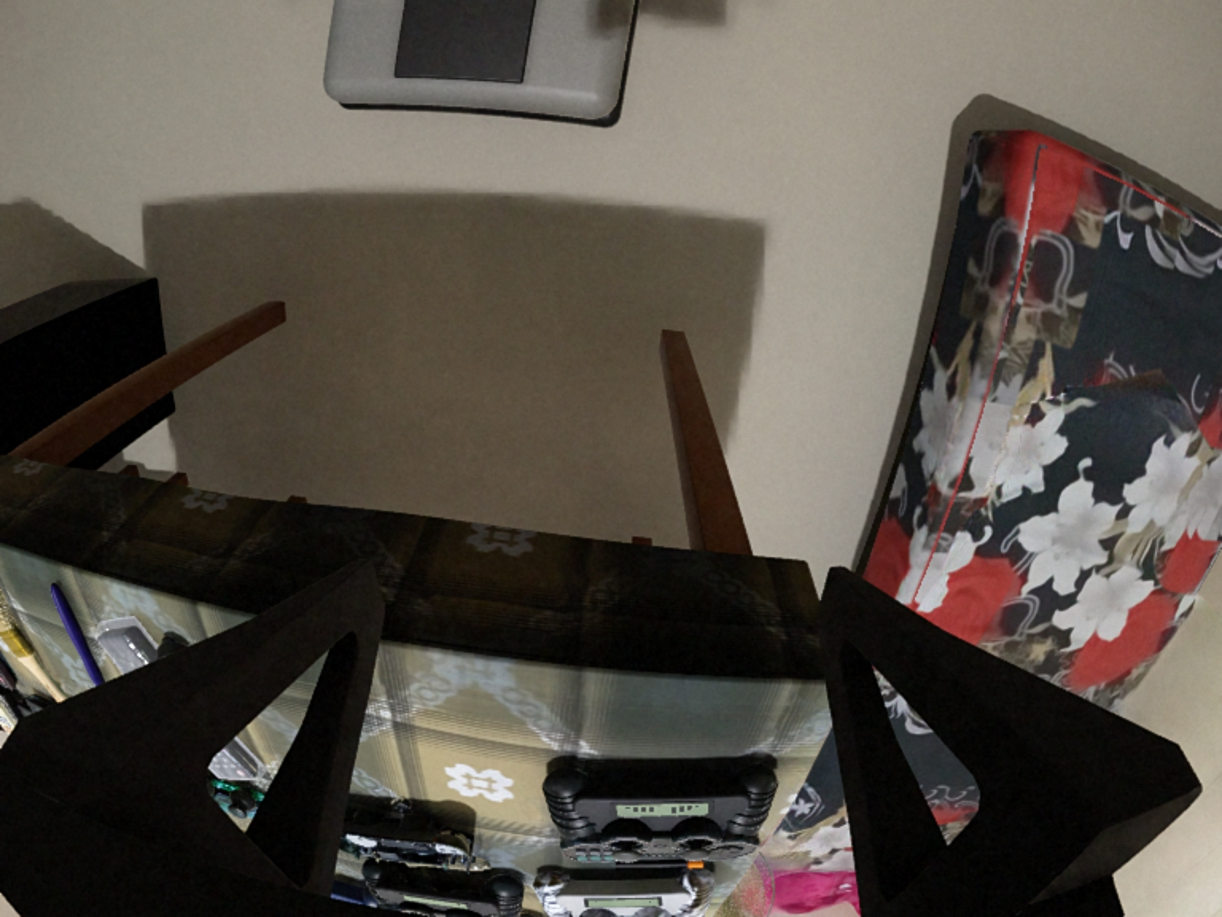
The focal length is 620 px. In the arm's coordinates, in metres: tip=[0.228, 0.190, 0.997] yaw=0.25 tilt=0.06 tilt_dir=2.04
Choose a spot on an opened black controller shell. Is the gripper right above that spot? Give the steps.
Opened black controller shell: at (396, 833)
Spot straight below the gripper: (623, 208)
Error right in the image: about -0.168 m
Error up in the image: about -0.374 m
Image right, in the arm's axes = (cos(yaw), sin(yaw)) = (cos(0.25), sin(0.25)) = (0.969, 0.247)
Image up, in the arm's axes = (-sin(yaw), cos(yaw)) = (-0.247, 0.969)
Move = error right * image right + error up * image up = -0.168 * (0.969, 0.247) + (-0.374) * (-0.247, 0.969) = (-0.070, -0.404) m
Target = tip + move = (0.228, 0.190) + (-0.070, -0.404) = (0.158, -0.214) m
Distance to move = sqrt((-0.070)^2 + (-0.404)^2) = 0.410 m
Lined up (within 0.02 m)? 0.410 >= 0.02, so no
